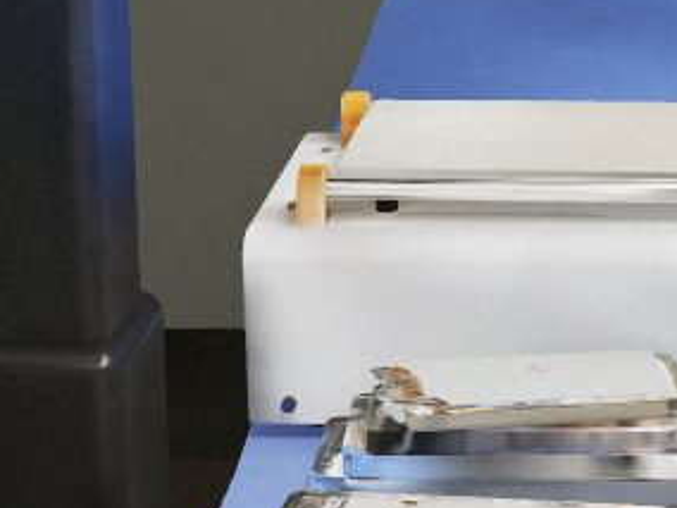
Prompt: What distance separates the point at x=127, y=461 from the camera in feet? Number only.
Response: 7.7

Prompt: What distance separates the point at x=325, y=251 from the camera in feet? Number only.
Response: 6.5

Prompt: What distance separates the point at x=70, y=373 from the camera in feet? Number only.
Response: 7.7

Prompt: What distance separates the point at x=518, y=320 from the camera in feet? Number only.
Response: 6.5

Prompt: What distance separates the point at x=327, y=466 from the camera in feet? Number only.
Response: 6.4

